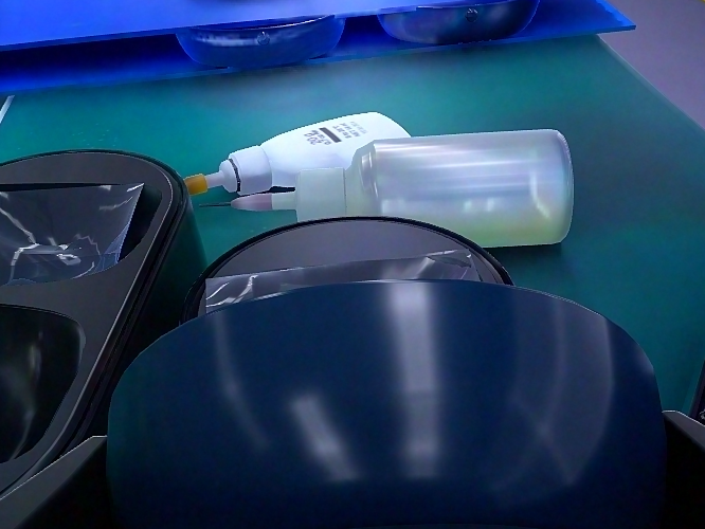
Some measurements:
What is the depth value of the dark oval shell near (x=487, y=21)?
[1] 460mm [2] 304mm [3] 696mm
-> 1
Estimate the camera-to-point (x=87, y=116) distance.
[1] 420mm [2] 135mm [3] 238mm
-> 1
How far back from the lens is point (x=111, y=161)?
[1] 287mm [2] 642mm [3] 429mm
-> 1
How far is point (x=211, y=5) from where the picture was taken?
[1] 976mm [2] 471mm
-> 2
